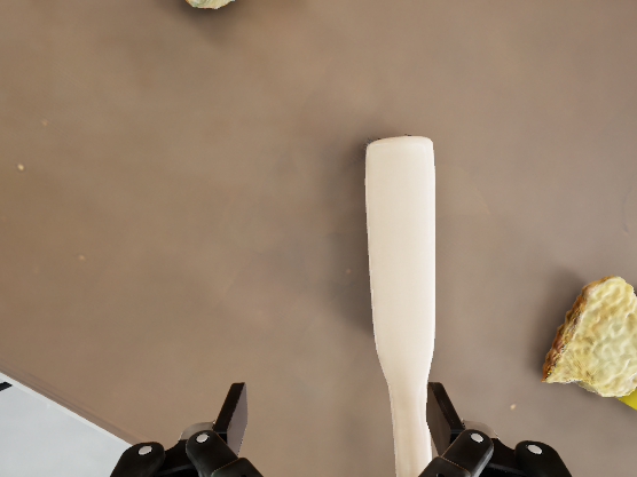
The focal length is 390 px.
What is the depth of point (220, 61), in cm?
24.6
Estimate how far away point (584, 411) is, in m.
0.311
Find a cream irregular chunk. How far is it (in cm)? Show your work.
Position in the image: (605, 318)
Edges: (582, 387), (631, 285)
Size in pixels = √((631 − 582)² + (387 − 285)²) = 113 px
Real size ≈ 8.1 cm
Distance = focal length × real size / size in pixels = 390 × 8.1 / 113 = 28.0 cm
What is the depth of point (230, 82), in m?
0.249
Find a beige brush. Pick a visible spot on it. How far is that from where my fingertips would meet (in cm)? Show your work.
Where the fingertips would meet: pixel (336, 385), depth ≈ 20.1 cm
Beige brush: pixel (396, 173), depth ≈ 21.2 cm
Forward = object depth − fingertip depth = 21.2 − 20.1 = 1.1 cm
Right of the fingertips ≈ 3.3 cm
Down from the fingertips ≈ -11.2 cm
Distance = √(forward² + right² + down²) = √(1.1² + 3.3² + (-11.2)²) = 11.7 cm
